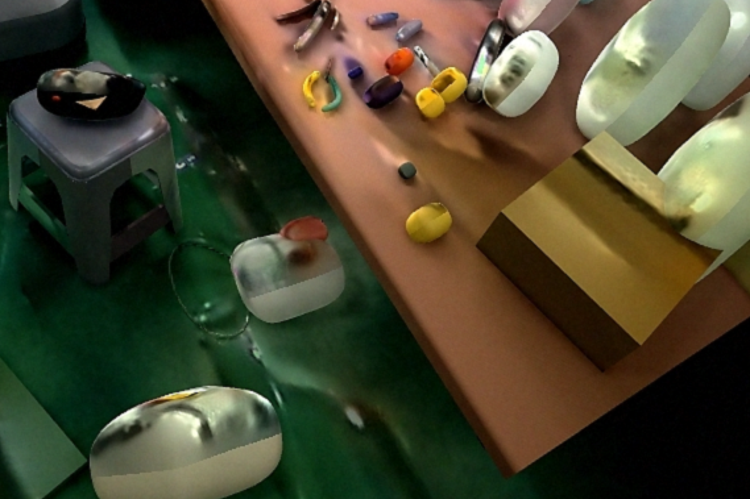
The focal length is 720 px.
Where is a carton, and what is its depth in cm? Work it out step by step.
Pixel: (605, 204)
Endpoints: (537, 182), (668, 313)
Size in pixels = sqrt((668 - 537)^2 + (313 - 182)^2) = 185 px
Physical size: about 35.6 cm
Depth = focal length * physical size / size in pixels = 720 * 35.6 / 185 = 138.6 cm
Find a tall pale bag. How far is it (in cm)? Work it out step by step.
Pixel: (661, 29)
Endpoints: (615, 34), (685, 94)
Size in pixels = sqrt((685 - 615)^2 + (94 - 34)^2) = 92 px
Physical size: about 22.1 cm
Depth = focal length * physical size / size in pixels = 720 * 22.1 / 92 = 173.0 cm
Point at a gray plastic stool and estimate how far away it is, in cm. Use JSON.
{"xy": [58, 144], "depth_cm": 168.8}
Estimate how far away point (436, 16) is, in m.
1.93
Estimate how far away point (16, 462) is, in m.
1.67
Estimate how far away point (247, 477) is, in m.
1.67
